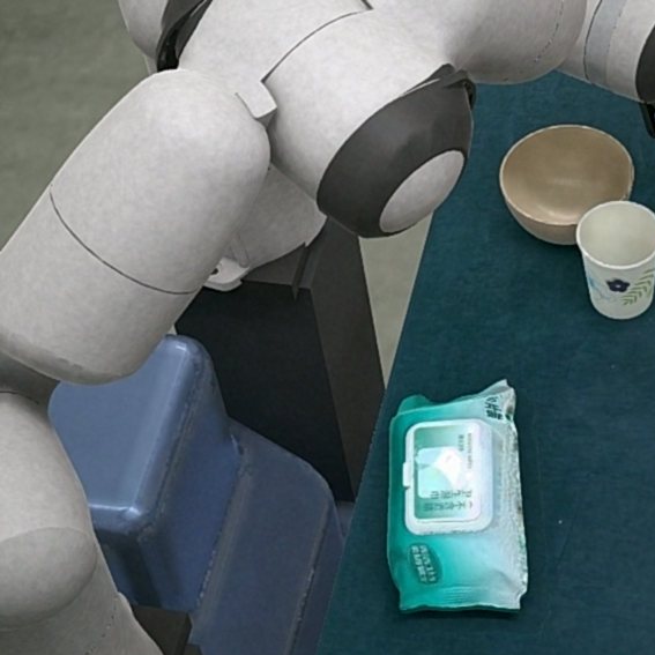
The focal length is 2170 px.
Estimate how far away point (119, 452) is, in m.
1.77
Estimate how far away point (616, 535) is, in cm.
172.0
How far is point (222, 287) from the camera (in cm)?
188.8
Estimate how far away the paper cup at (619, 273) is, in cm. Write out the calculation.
Physical span ≈ 10.0 cm
Opposite edges: (619, 201), (619, 318)
Span in the image = 318 - 201 = 117 px
Distance from the camera = focal length * physical span / span in the image = 2170 * 10.0 / 117 = 185.5 cm
